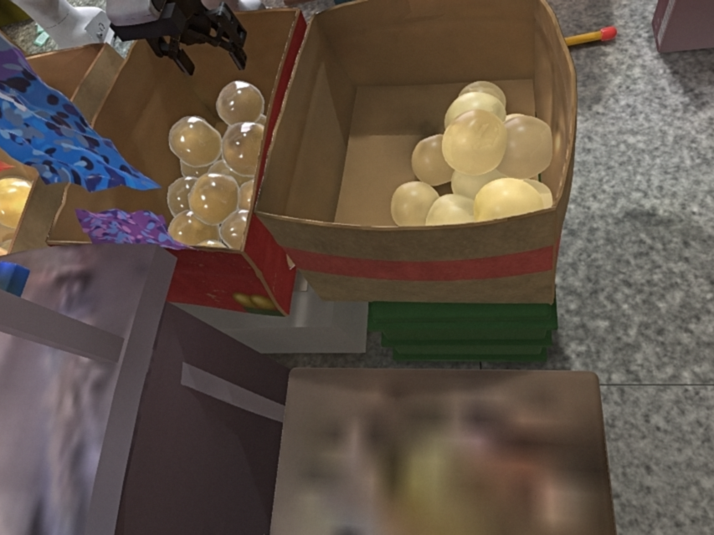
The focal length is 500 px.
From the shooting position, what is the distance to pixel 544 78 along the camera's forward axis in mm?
747

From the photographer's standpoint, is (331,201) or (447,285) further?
(331,201)

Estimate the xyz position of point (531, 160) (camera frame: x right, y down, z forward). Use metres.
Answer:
(0.224, -0.138, 0.642)

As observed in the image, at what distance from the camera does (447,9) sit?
0.727 m

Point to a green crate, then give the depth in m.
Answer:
[490, 333], 0.799 m

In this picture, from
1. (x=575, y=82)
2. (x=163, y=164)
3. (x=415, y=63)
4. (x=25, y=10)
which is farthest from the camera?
(x=25, y=10)

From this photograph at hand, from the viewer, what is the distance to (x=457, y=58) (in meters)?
0.809

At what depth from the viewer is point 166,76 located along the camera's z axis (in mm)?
884

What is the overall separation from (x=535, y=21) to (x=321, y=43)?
31.9cm

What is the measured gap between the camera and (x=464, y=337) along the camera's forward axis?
82.7 centimetres

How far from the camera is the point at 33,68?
90.5 cm

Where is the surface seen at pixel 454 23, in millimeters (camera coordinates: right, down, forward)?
(146, -365, 749)

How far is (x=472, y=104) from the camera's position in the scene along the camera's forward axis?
705 millimetres

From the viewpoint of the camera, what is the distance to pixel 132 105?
82.0cm

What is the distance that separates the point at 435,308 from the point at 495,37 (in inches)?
16.49

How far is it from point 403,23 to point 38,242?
63.3cm

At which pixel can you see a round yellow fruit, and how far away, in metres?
(243, 107), 0.830 metres

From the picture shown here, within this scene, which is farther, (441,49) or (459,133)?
(441,49)

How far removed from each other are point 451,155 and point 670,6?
0.728m
